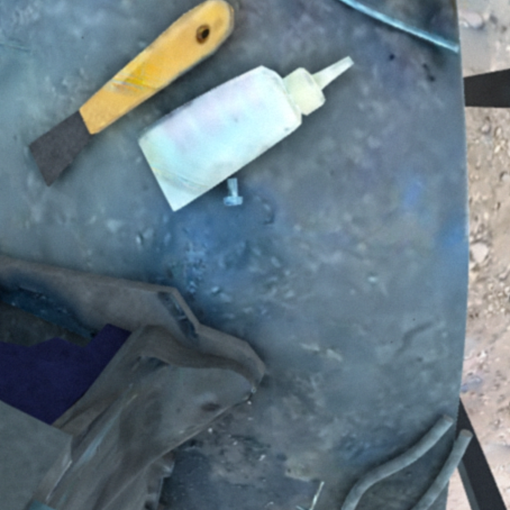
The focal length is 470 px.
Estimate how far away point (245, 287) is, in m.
0.27
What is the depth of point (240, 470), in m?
0.30
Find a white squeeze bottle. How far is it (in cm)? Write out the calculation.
Position in the image: (251, 124)
Opposite edges: (197, 96), (241, 167)
Apparent span = sqrt((241 - 197)^2 + (167 - 96)^2) = 84 px
Real span ≈ 4.4 cm
Depth = focal length * real span / apparent span = 470 * 4.4 / 84 = 24.6 cm
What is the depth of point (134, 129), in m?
0.25
